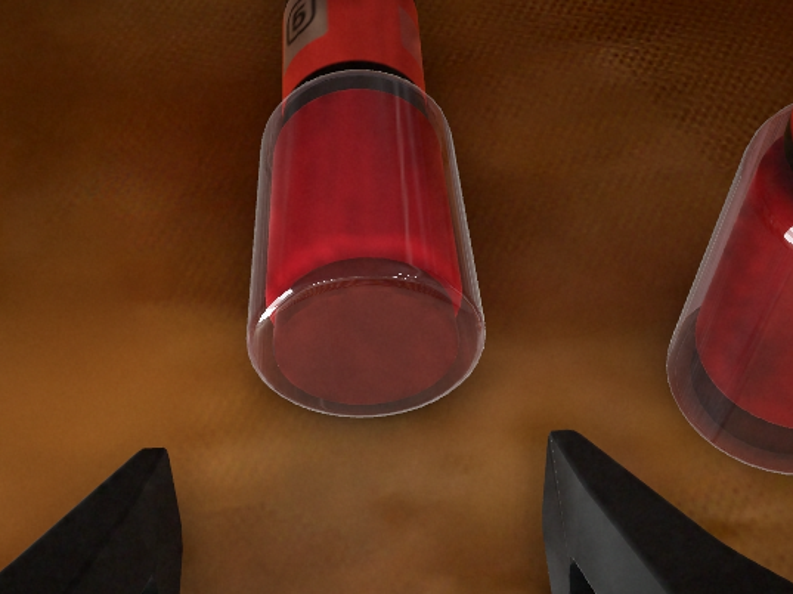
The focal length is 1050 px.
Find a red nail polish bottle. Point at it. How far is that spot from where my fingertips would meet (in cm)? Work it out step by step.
Where the fingertips would meet: pixel (359, 482), depth ≈ 11.9 cm
Red nail polish bottle: pixel (337, 214), depth ≈ 12.4 cm
Ahead = object depth - fingertip depth = 12.4 - 11.9 = 0.5 cm
Right of the fingertips ≈ -0.2 cm
Down from the fingertips ≈ -3.1 cm
Distance = √(ahead² + right² + down²) = √(0.5² + (-0.2)² + (-3.1)²) = 3.1 cm
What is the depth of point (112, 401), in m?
0.146
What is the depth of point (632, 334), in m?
0.148
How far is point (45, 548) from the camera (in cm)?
8.8
